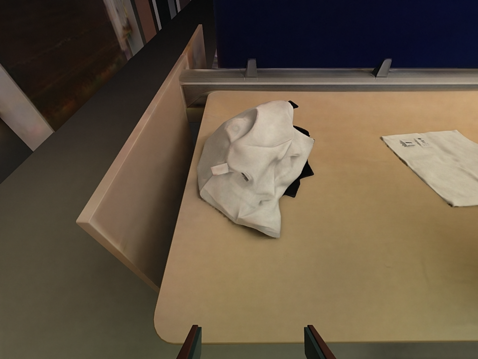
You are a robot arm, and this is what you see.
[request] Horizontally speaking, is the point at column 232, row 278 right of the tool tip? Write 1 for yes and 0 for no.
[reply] 0
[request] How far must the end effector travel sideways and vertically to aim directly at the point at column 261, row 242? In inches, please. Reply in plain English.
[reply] Lining up the fingers on the point at column 261, row 242 means moving them 1.5 inches right and 0.5 inches up.
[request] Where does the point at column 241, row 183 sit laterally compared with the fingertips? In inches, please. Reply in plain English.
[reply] The arm's lateral step to align the jaws with the point at column 241, row 183 is 0.2 inches left.
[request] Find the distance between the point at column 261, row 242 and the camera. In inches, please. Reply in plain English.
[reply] The camera depth at the point at column 261, row 242 is 17.6 inches.
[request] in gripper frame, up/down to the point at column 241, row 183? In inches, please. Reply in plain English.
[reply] In the gripper's frame, the point at column 241, row 183 sits relative to its pointing line, up or down, at 5.8 inches up.
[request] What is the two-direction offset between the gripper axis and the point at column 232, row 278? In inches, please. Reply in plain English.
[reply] To line the gripper up with the point at column 232, row 278 in its own frame, it should move 0.9 inches left and 1.8 inches down.
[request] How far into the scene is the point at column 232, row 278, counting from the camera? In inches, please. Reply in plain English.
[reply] The camera sees the point at column 232, row 278 at a depth of 15.7 inches.
